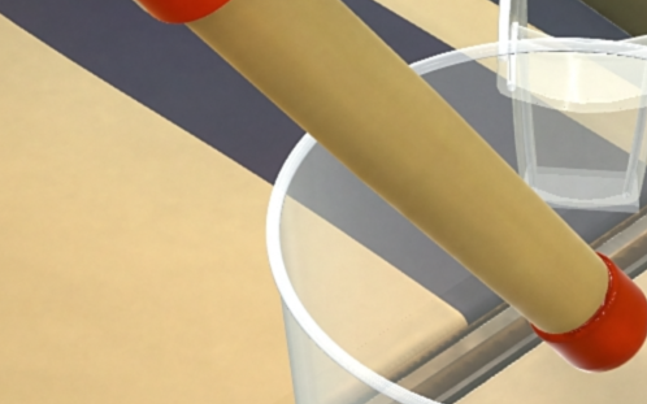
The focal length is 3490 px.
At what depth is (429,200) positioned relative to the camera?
1.292ft

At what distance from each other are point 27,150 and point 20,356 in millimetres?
57

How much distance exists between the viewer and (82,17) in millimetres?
663

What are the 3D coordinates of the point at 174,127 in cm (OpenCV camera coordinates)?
(-2.7, -1.3, 63.6)

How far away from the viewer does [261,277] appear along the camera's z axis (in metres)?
0.60

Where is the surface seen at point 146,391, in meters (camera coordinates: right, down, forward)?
(-0.029, 0.032, 0.580)

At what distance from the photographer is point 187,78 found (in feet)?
2.12

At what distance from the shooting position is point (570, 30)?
83.7cm

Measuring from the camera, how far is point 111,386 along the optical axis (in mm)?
581

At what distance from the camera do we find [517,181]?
403 mm

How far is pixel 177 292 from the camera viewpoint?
59.9 centimetres

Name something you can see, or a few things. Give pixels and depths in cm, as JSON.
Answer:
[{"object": "marker", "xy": [322, 69], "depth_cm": 37.7}]

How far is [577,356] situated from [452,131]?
41 mm
